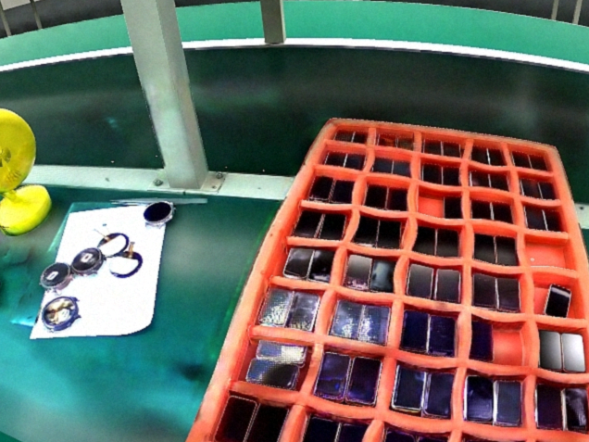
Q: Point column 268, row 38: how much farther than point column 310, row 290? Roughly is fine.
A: Roughly 22 inches farther from the camera.
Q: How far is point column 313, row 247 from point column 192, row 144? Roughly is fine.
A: About 8 inches, straight-line.
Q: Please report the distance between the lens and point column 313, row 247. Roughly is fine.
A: Maybe 18 inches.
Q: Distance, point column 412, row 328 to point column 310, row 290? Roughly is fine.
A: approx 4 inches
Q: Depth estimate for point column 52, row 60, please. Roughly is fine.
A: Roughly 43 inches.
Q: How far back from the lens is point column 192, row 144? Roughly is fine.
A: About 21 inches.
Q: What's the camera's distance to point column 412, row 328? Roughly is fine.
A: Point column 412, row 328 sits about 15 inches away.
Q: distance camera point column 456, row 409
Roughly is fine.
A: I'd say 12 inches.
